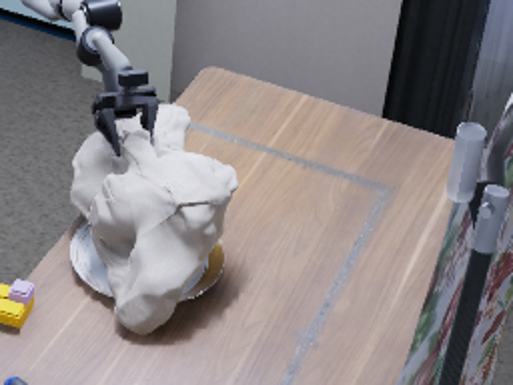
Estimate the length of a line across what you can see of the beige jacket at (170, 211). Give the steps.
Real size ≈ 26.0 cm
Edge pixels: (92, 243), (238, 185)
Apparent size = √((238 − 92)² + (243 − 185)²) = 157 px
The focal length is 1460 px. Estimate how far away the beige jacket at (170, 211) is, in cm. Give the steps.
Distance = focal length × real size / apparent size = 1460 × 26.0 / 157 = 241.8 cm
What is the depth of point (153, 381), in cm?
225.1
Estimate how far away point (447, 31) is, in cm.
404.8
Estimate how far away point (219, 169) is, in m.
2.40
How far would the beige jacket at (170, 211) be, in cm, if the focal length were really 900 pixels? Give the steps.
Distance = focal length × real size / apparent size = 900 × 26.0 / 157 = 149.0 cm
